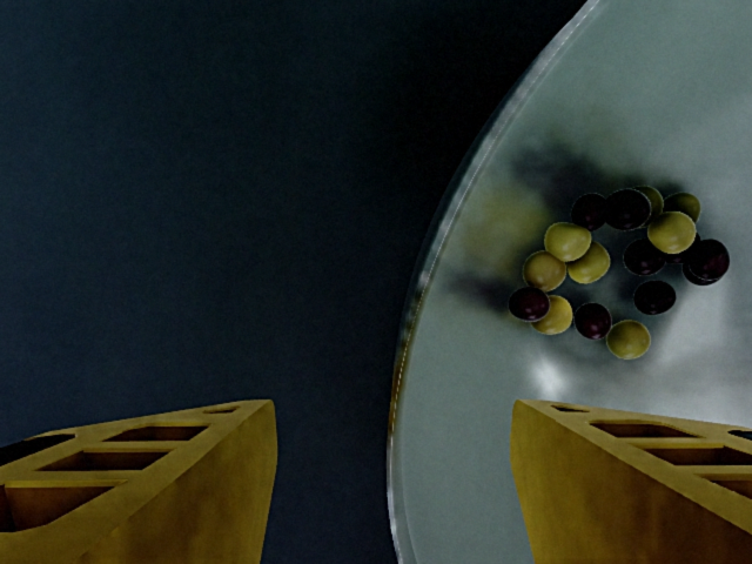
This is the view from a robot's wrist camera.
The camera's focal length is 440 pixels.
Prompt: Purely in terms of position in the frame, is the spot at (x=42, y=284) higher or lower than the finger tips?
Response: The spot at (x=42, y=284) is higher in the frame.

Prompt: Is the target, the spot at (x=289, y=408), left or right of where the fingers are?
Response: My answer: left.

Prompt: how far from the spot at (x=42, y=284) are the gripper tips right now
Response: 13.3 cm from the fingertips.

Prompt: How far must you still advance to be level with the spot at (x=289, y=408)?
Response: Still 7.6 cm.

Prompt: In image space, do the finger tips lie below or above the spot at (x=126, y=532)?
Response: In the photo, the finger tips are above the spot at (x=126, y=532).

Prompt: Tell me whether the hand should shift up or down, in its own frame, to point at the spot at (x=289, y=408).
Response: The gripper should go down.

